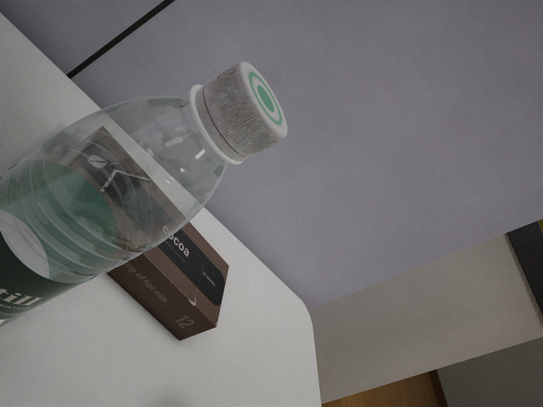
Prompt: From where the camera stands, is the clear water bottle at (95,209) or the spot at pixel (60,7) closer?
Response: The clear water bottle at (95,209), by the look of it.

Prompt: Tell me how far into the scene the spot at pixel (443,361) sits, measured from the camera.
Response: Maybe 31.4 in.

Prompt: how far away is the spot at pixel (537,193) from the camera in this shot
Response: Roughly 18.5 in from the viewpoint.

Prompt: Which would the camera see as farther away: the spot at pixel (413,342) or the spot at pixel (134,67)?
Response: It would be the spot at pixel (413,342).

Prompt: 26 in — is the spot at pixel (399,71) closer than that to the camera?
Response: Yes.

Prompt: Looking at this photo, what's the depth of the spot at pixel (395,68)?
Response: Around 14.7 in.

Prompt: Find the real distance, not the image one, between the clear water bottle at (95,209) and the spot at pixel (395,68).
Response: About 11.6 in.

